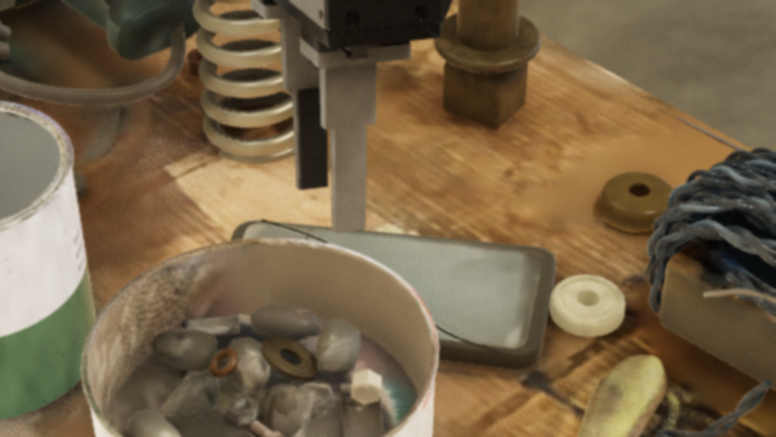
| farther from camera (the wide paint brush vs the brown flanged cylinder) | brown flanged cylinder |
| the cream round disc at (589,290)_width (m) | 0.036 |
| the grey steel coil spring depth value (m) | 0.848 |
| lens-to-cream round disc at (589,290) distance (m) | 0.800 |
